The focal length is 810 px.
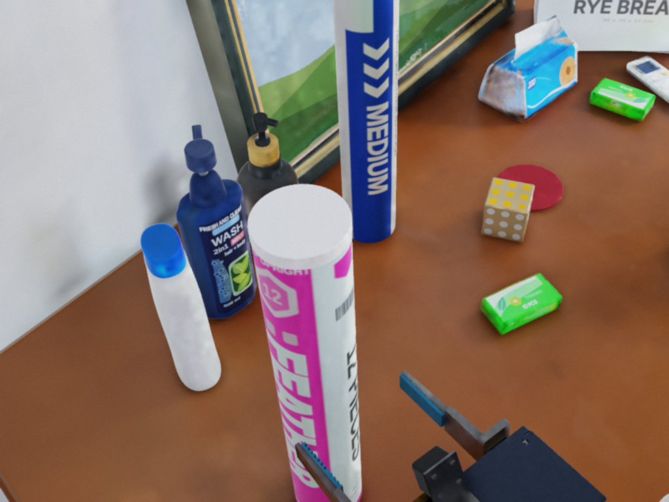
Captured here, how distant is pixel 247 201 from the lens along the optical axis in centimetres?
96.0

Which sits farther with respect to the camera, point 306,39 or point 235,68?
point 306,39

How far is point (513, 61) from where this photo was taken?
3.823ft

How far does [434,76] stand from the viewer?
1.265 m

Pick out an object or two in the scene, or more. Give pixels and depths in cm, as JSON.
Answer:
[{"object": "blue tissue pack", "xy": [528, 93], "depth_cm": 117.7}, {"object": "blue pump bottle", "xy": [199, 216], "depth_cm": 85.4}, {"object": "white bottle", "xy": [195, 360], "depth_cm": 87.6}, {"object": "patterned beige block", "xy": [505, 222], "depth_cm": 102.3}, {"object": "small green packet", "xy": [517, 304], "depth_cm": 94.8}]

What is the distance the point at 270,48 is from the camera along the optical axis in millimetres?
997

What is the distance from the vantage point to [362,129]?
2.999 ft

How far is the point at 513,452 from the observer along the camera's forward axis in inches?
21.85

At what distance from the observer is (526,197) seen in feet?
3.342

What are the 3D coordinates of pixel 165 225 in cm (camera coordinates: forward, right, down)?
(80.0, -16.8, -2.5)

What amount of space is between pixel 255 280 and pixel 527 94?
49.8 cm

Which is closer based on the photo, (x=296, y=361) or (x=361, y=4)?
(x=296, y=361)

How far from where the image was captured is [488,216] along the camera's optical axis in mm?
1026

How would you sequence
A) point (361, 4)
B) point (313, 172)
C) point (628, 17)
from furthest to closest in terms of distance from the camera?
point (628, 17) > point (313, 172) > point (361, 4)

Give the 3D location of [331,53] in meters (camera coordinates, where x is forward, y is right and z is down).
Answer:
(1.081, -0.004, -0.264)

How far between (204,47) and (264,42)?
0.088 m

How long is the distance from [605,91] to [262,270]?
849 millimetres

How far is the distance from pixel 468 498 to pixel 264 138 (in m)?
0.519
